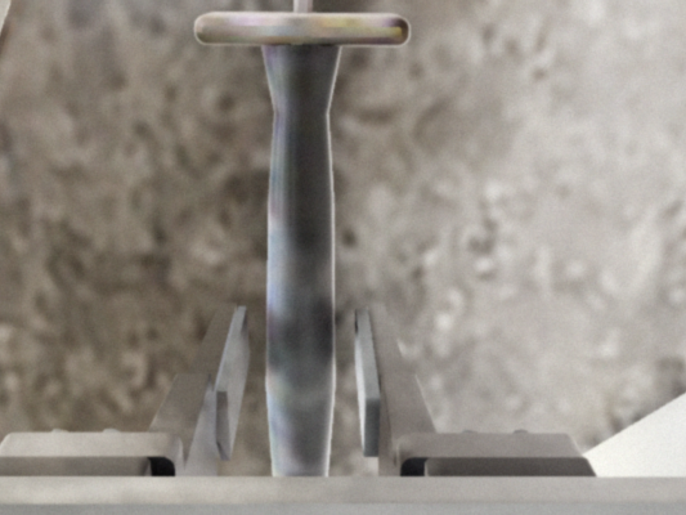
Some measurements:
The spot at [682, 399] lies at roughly 21.5 cm from the camera.
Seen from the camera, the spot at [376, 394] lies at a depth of 14.4 cm.
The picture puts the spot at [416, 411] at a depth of 12.9 cm.
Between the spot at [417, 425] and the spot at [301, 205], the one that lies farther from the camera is the spot at [301, 205].
